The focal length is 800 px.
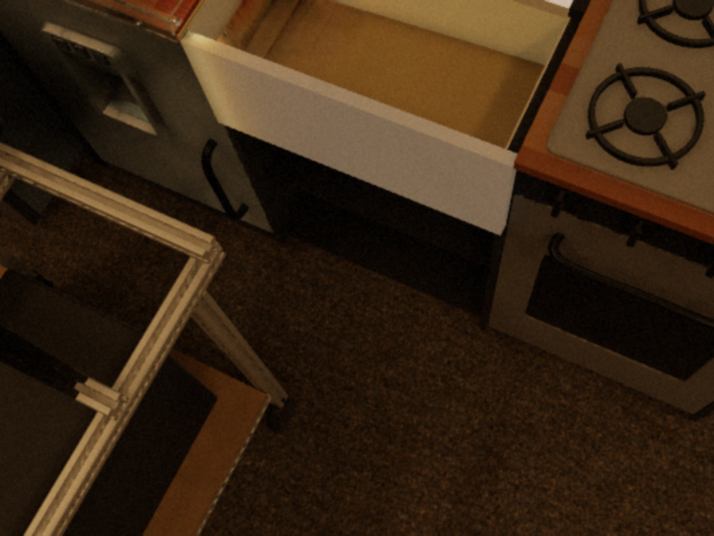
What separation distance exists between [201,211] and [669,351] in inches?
28.32

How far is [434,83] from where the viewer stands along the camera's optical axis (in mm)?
800

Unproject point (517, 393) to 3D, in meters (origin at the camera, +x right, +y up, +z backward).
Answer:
(0.223, -0.174, -1.108)

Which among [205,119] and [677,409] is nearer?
[205,119]

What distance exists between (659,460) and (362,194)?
528 millimetres

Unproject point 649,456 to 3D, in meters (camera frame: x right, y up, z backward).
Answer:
(0.389, -0.251, -1.061)

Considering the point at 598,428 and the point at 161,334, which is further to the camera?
the point at 598,428

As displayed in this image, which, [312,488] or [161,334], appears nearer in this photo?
[161,334]

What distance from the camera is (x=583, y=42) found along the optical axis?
2.267 ft

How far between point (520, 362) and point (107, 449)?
0.65 m

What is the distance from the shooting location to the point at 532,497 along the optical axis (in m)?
1.06

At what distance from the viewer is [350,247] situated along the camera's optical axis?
118.0cm

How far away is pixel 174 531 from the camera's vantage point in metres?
0.92

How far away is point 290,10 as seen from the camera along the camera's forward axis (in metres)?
0.86

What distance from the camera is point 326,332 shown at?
1166 millimetres

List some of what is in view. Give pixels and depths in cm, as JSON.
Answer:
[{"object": "oven", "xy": [563, 295], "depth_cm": 90.5}]

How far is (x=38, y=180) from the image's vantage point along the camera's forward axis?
2.260 feet

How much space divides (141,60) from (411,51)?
292 mm
